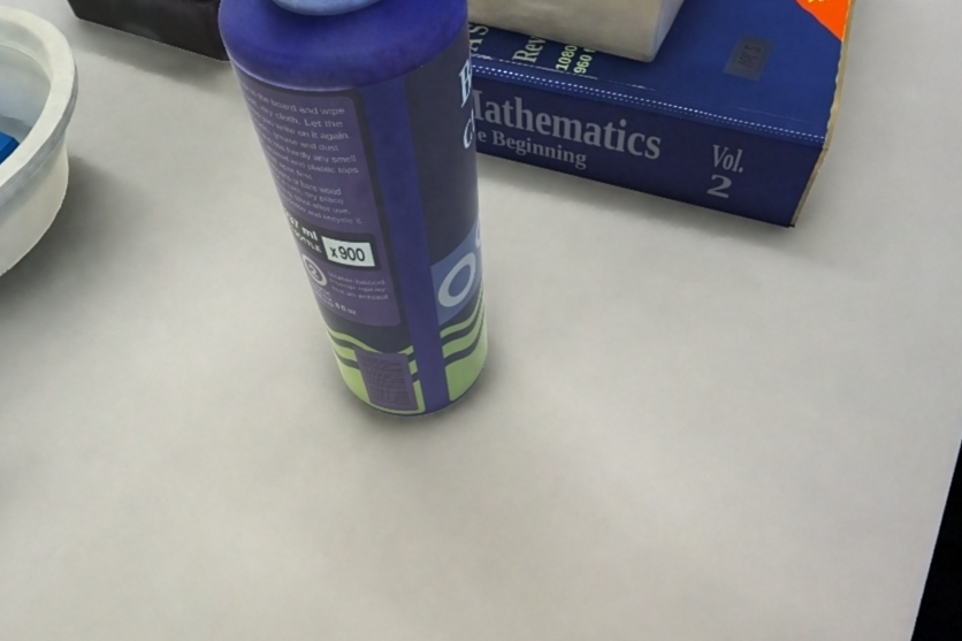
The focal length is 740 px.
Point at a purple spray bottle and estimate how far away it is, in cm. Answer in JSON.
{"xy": [397, 200], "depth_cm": 16.1}
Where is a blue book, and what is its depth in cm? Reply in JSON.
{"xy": [786, 20], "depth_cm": 28.5}
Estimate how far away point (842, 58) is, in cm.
27.0
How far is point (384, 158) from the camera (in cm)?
15.1
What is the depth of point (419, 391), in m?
0.225
